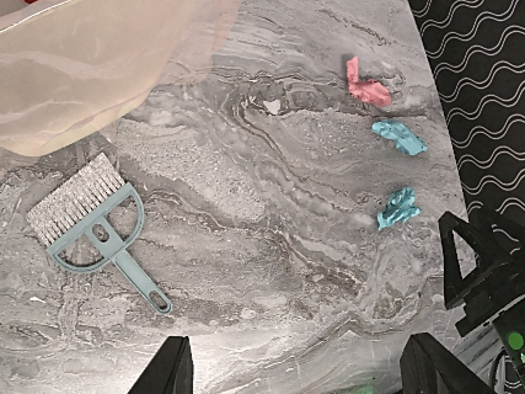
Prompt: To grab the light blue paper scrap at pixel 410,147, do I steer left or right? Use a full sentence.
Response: For the light blue paper scrap at pixel 410,147, it's right.

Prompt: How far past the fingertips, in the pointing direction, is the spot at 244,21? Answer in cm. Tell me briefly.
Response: Around 41.1 cm to go.

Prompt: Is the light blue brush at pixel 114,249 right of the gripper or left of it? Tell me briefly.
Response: Pretty sure it's left.

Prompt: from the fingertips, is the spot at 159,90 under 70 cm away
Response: yes

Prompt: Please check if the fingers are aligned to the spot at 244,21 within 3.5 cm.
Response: no

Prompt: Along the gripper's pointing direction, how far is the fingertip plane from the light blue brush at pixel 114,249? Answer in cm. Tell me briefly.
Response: Close to 21.2 cm.

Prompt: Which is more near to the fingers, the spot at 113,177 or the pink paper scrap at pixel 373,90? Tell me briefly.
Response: The spot at 113,177 is closer.

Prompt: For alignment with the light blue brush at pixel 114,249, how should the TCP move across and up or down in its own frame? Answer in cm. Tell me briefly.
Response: Move the gripper 15.3 cm left and 13.7 cm down.

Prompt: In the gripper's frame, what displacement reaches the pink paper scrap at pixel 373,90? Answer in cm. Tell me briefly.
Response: Go 12.7 cm right, 3.8 cm down and 40.8 cm forward.

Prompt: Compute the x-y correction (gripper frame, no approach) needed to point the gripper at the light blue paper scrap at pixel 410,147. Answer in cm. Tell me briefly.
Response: The gripper should go 18.1 cm right and 10.8 cm down.

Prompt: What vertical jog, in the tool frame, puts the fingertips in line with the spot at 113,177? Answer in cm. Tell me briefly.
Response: Move the gripper 8.0 cm down.

